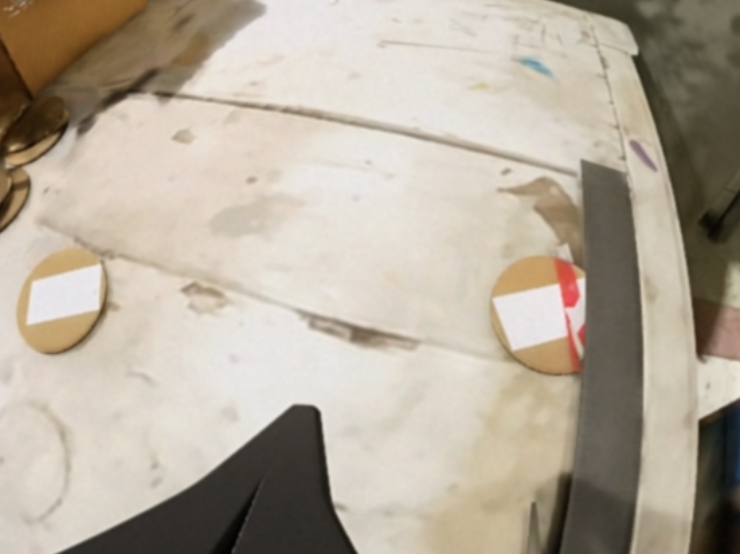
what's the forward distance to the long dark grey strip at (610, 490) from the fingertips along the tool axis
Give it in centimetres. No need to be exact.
The long dark grey strip at (610, 490) is 3 centimetres ahead.
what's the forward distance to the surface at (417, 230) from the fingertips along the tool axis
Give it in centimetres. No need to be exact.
The surface at (417, 230) is 13 centimetres ahead.
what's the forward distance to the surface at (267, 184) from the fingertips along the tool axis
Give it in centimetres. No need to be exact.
The surface at (267, 184) is 15 centimetres ahead.
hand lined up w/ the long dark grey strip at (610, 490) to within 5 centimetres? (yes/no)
No.
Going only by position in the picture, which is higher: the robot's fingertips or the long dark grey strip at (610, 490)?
The robot's fingertips are higher in the picture.
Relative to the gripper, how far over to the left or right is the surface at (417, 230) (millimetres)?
For the surface at (417, 230): 30 millimetres to the right.
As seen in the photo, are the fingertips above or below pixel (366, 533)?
The fingertips appear above pixel (366, 533) in the photo.
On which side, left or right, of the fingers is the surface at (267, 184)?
It's left for the surface at (267, 184).
